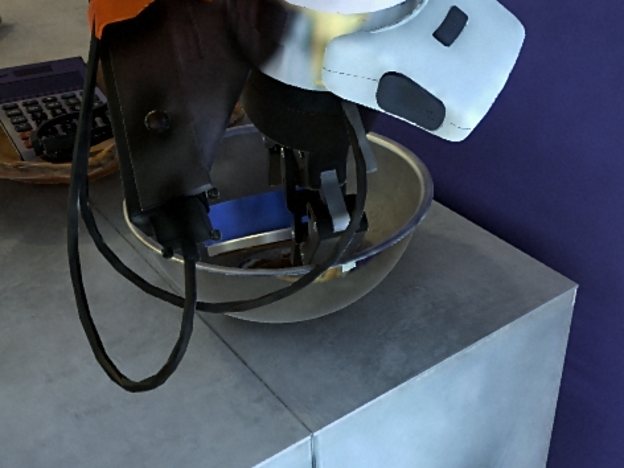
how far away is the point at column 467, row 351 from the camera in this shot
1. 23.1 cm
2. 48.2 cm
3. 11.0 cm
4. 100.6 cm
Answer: 2.
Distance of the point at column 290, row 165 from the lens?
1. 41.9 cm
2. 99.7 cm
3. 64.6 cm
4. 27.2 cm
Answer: 1.
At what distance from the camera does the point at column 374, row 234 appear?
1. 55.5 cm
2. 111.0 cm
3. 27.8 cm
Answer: 1.
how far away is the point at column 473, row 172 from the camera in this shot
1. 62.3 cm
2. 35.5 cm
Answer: 1.
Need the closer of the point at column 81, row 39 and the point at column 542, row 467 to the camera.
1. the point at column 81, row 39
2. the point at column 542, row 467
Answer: 2.
